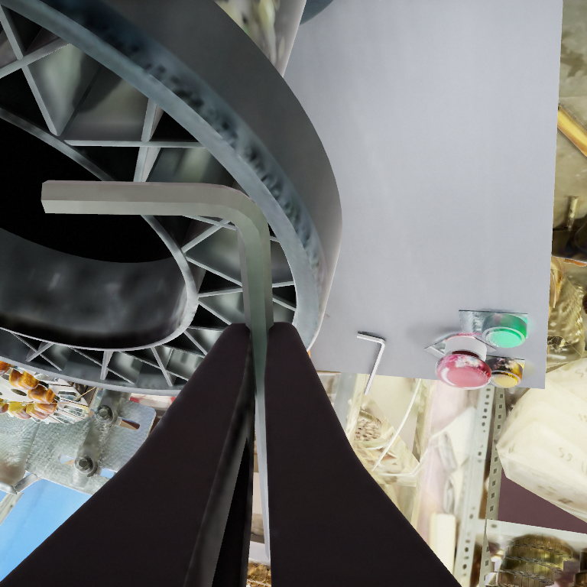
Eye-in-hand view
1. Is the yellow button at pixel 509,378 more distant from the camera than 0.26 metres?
Yes.
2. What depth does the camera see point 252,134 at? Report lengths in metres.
Around 0.115 metres.
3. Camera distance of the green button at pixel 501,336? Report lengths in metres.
Around 0.455 metres.
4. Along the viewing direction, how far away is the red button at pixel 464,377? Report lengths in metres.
Around 0.481 metres.
